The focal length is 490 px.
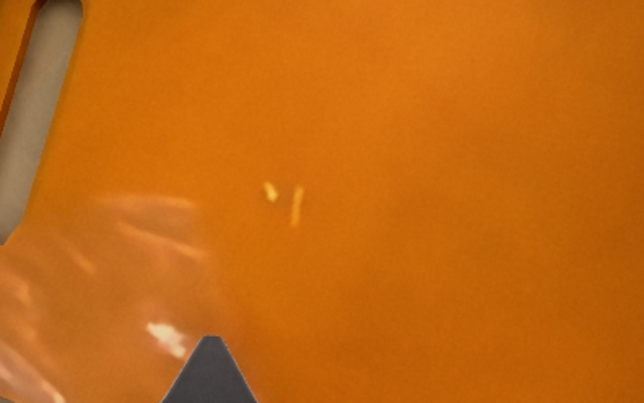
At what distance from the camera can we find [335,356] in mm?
123

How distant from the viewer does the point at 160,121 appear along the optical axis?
0.440 feet

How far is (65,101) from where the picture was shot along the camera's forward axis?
136mm

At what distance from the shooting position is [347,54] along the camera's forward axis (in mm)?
135

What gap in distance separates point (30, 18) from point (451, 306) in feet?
0.49

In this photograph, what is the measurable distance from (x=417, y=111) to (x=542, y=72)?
0.03 meters

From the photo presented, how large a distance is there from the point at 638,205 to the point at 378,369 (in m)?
0.07

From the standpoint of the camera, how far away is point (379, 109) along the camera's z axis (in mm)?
133

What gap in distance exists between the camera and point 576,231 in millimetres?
127

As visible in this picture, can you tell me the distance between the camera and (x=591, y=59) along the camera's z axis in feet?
0.44

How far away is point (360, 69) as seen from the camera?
134 mm

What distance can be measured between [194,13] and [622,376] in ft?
0.45

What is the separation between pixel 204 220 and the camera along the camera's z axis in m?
0.13

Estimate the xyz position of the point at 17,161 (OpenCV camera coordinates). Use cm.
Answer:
(-9.7, -1.3, 13.8)

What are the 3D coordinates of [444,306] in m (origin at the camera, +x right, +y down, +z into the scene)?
(0.027, 0.025, 0.125)

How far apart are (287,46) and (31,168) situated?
0.09 m

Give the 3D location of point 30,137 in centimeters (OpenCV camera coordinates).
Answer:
(-9.3, -2.1, 13.9)
